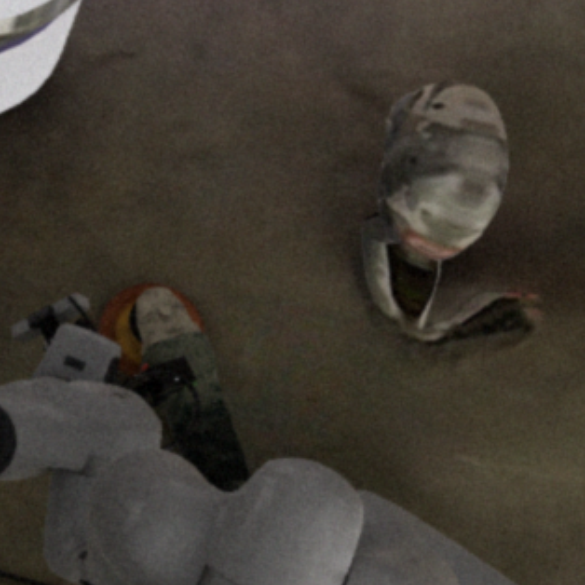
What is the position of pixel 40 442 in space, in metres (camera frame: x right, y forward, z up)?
(-0.230, 3.770, -0.137)

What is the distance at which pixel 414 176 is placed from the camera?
4.16m

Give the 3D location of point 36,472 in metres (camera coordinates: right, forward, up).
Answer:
(-0.236, 3.817, -0.166)

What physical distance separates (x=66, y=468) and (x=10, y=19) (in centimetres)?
58.2

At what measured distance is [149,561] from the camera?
3.46m

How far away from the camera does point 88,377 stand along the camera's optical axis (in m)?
3.89

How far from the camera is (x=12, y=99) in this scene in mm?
4345

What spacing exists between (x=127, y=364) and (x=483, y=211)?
39.6 centimetres

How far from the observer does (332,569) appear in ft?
11.25

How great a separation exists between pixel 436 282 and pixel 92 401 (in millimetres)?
595

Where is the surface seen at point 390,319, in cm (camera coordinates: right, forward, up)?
(10.1, 426.5, -2.8)

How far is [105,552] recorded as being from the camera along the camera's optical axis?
3.51 m

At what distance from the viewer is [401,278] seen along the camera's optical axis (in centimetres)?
422.7

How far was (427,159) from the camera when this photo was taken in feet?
13.61

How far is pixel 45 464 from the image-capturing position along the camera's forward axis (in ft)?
12.40
